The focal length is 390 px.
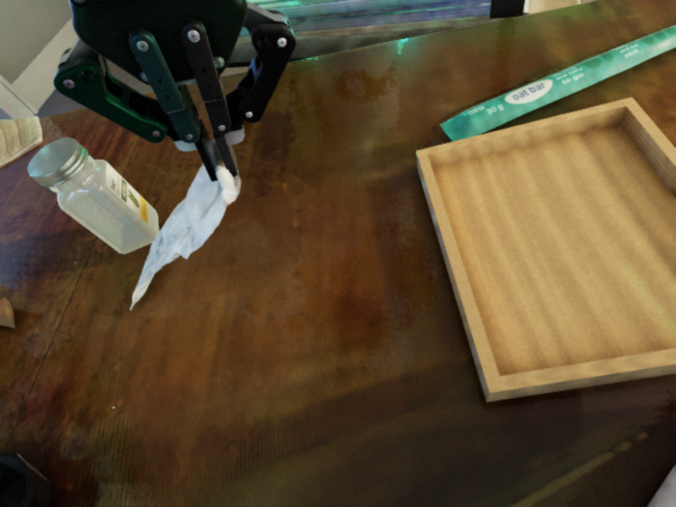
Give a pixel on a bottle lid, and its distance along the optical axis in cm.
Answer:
(48, 161), 30.5 cm

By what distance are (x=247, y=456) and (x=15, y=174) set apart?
0.50 meters

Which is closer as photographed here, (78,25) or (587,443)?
(78,25)

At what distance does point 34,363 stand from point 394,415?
31.4cm

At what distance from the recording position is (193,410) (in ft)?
0.93

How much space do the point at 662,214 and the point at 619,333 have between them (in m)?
0.10

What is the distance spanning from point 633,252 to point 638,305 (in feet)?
0.13

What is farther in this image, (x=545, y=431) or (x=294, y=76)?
(x=294, y=76)

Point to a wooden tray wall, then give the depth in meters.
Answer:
(463,295), 0.254 meters

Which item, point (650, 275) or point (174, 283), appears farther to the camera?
point (174, 283)

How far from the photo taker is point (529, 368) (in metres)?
0.24

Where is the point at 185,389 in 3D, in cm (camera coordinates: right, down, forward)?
(-11.4, 10.2, 29.3)

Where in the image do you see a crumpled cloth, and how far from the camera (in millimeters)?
(201, 211), 291 millimeters

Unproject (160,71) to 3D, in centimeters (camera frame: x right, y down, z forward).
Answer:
(-9.3, -9.5, 20.4)

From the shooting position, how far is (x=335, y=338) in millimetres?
286

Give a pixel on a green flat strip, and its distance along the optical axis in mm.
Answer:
(468,127), 354 mm

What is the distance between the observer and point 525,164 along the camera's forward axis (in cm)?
31.8

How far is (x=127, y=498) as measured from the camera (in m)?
0.26

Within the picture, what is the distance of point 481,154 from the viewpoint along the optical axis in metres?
0.33

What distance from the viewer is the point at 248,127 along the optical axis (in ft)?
1.46

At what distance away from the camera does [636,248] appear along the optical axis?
260 millimetres
